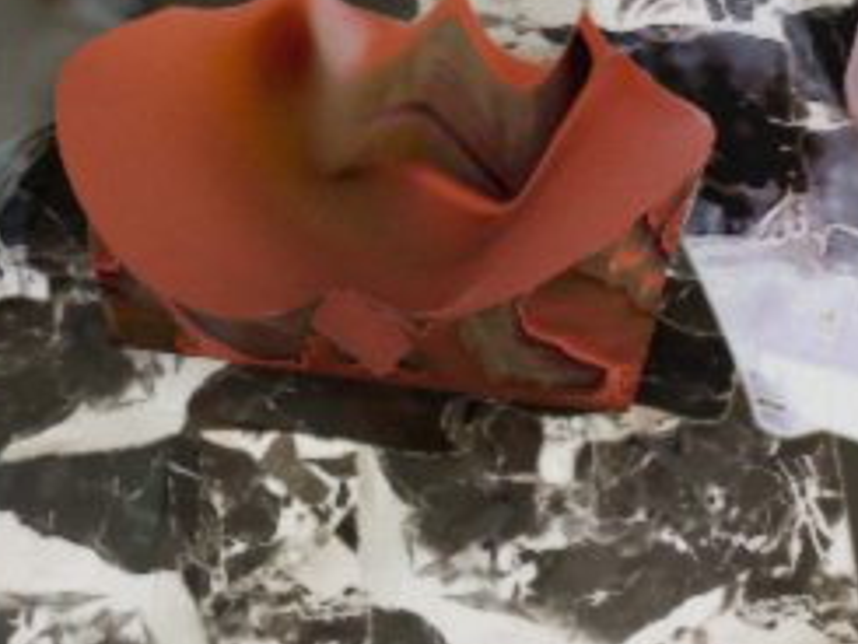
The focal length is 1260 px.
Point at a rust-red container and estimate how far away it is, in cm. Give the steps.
Pixel: (488, 271)
Opposite edges: (56, 133), (689, 216)
Size in pixels = √((689 − 56)² + (216 − 133)²) = 638 px
Real size ≈ 21.9 cm
Depth = focal length × real size ÷ size in pixels = 1260 × 21.9 ÷ 638 = 43.3 cm
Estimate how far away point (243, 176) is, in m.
0.45
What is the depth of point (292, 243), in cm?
45.0
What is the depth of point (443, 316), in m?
0.41
